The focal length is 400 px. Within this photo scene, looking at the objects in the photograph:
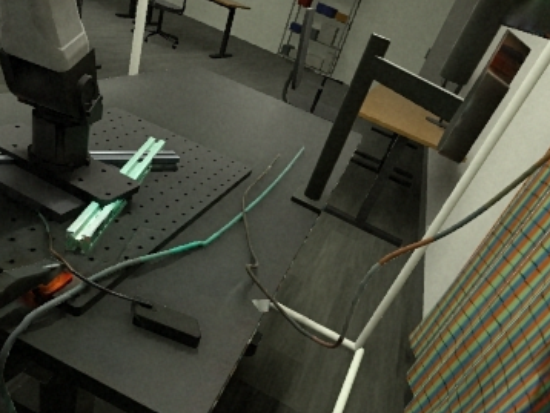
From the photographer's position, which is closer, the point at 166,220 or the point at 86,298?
the point at 86,298

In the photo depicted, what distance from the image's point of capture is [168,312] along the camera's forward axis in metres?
0.388

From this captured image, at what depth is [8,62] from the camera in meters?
0.407

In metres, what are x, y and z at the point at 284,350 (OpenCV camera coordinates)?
(0.037, 0.605, 1.617)

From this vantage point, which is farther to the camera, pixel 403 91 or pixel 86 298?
pixel 403 91

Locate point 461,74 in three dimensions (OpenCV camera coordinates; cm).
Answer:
(19.3, -13.5, 43.1)

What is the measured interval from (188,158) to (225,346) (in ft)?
1.313

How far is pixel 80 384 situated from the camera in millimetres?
333

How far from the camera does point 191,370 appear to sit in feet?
1.178

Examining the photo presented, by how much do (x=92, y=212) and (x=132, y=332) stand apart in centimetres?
16.1

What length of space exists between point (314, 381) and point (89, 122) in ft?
4.494

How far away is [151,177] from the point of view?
0.616 m

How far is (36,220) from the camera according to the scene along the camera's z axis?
1.480 feet

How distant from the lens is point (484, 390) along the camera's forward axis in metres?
1.015

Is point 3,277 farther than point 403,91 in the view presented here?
No

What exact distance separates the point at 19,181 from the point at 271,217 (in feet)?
1.142

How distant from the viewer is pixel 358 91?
64.0cm
